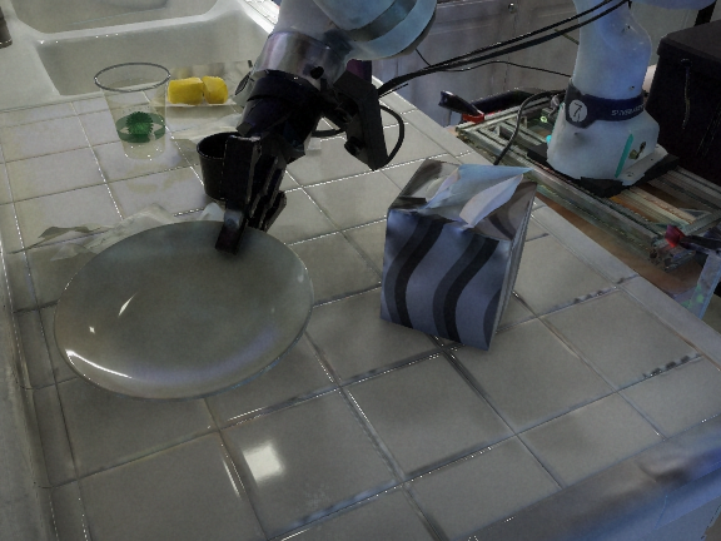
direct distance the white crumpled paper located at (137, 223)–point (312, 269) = 21 cm
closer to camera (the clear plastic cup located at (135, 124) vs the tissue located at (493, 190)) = The tissue
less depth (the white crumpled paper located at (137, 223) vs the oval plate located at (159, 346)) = The oval plate
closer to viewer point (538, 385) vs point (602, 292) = Point (538, 385)
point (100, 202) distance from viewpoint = 86 cm
